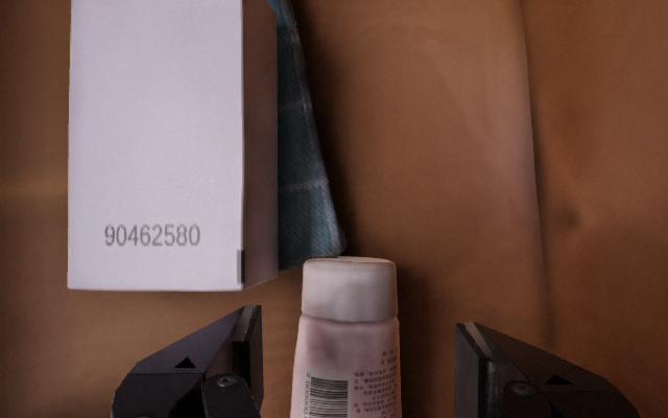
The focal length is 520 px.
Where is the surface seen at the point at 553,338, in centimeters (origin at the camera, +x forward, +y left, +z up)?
(18.8, -7.9, -4.6)

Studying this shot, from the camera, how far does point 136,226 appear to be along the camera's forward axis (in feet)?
0.49

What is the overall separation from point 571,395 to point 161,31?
137 mm

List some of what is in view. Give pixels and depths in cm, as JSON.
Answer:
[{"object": "small white carton", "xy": [149, 183], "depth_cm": 15.0}]

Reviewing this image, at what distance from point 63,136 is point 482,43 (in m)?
0.16

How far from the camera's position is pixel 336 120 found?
0.20m

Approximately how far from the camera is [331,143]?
0.20 m

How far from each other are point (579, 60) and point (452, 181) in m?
0.06

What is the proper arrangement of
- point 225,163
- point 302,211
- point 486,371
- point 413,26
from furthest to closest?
point 413,26 > point 302,211 > point 225,163 > point 486,371

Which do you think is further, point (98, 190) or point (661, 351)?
point (98, 190)

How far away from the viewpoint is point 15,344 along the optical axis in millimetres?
188

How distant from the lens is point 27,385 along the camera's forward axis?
187mm

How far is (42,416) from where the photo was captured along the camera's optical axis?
0.19 meters

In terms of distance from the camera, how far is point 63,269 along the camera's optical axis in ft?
0.63

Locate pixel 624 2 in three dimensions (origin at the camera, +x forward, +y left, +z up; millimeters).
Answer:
(137, -76, 54)

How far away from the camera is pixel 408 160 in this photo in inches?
7.70

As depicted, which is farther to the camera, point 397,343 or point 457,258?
point 457,258
